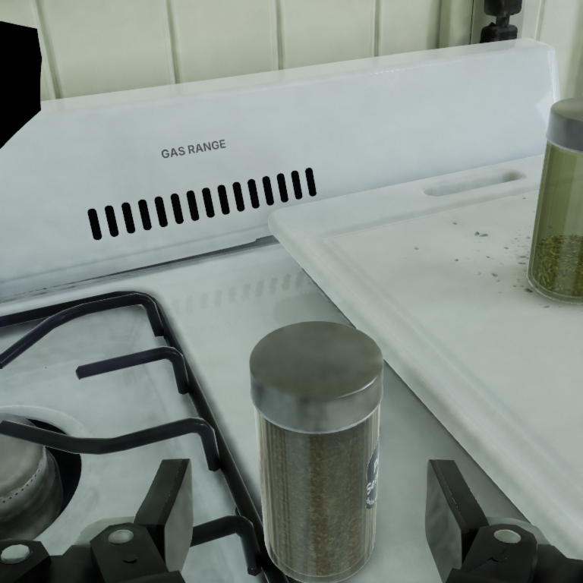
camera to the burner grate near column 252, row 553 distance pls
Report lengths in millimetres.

263

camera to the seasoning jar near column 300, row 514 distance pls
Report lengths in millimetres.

239

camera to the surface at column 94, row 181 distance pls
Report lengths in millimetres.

447

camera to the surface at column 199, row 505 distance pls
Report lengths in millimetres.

324

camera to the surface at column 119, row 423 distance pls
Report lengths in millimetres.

378

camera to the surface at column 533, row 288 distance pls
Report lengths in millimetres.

357

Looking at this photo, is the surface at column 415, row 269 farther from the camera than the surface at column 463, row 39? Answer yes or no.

no

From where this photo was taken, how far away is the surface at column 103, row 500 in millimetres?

332

